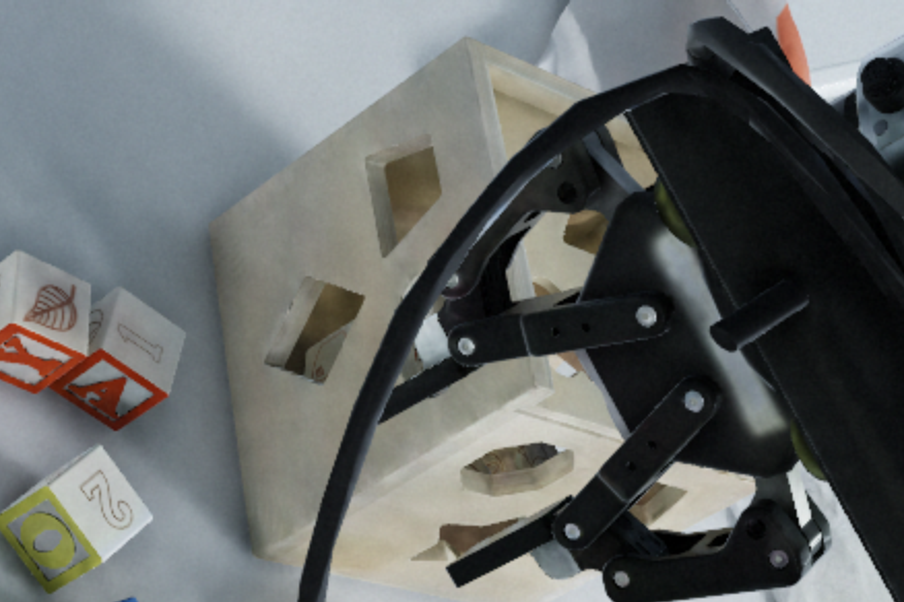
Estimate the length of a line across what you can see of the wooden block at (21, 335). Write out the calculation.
True size ≈ 4.2 cm
Opposite edges: (2, 381), (51, 266)
Size in pixels = √((51 − 2)² + (381 − 266)²) = 125 px
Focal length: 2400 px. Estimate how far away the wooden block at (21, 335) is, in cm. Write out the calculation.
Depth = focal length × true size / size in pixels = 2400 × 4.2 / 125 = 80.6 cm
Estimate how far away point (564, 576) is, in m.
0.67
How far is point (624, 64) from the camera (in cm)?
117.0
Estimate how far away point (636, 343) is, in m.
0.64
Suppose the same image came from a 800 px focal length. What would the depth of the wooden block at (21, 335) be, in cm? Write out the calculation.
Depth = focal length × true size / size in pixels = 800 × 4.2 / 125 = 26.9 cm
